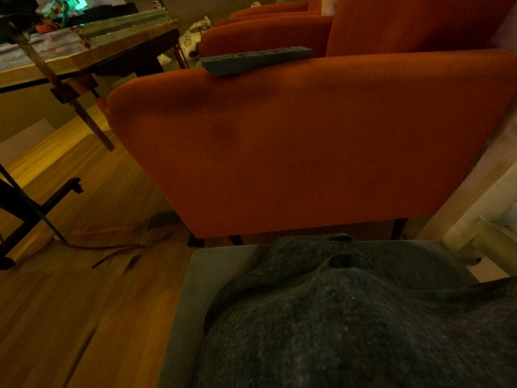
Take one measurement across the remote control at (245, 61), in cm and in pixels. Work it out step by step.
True size ≈ 17.3 cm
Edge pixels: (203, 67), (311, 52)
Size in pixels = √((311 − 203)² + (67 − 52)²) = 109 px
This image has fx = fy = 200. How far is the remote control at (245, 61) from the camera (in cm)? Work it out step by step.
Depth = focal length × true size ÷ size in pixels = 200 × 17.3 ÷ 109 = 31.7 cm
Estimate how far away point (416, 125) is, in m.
0.36
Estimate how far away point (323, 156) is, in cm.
41.5
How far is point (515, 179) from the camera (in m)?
0.20
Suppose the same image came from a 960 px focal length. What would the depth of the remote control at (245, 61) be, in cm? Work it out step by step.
Depth = focal length × true size ÷ size in pixels = 960 × 17.3 ÷ 109 = 152.4 cm
